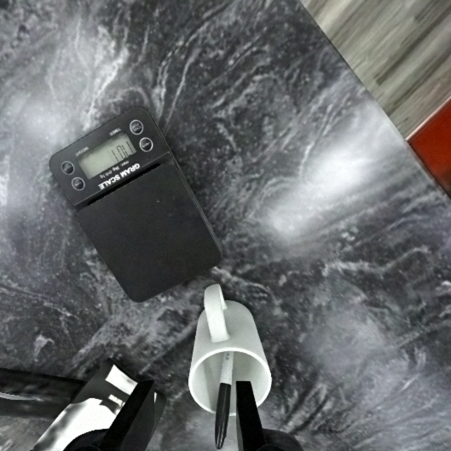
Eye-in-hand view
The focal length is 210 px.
Taken left-right from the claw, the black scale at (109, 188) is located 4.4 inches to the left.
For the TCP to aim directly at the black-capped utensil, the required in-plane correction is 0.5 inches to the right and 3.8 inches down.
Centering the tool tip on the spot at (83, 420) calls for a sideways translation of 5.8 inches to the left.
The lateral move that lines the hand up with the spot at (21, 406) is 10.2 inches to the left.
